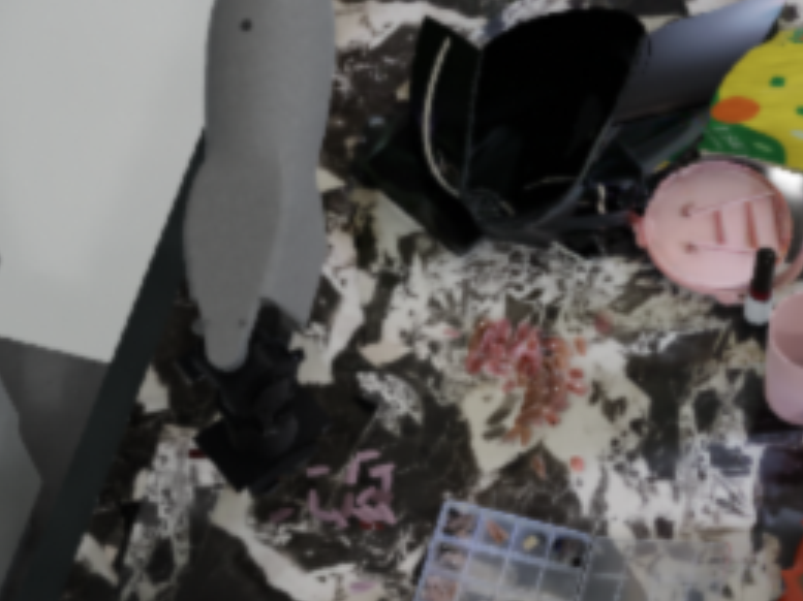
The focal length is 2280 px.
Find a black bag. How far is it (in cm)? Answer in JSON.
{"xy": [646, 91], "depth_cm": 214.3}
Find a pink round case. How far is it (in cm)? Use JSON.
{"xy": [730, 215], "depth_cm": 216.8}
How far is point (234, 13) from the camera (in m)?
1.838
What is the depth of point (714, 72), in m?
2.176
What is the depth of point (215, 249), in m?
1.801
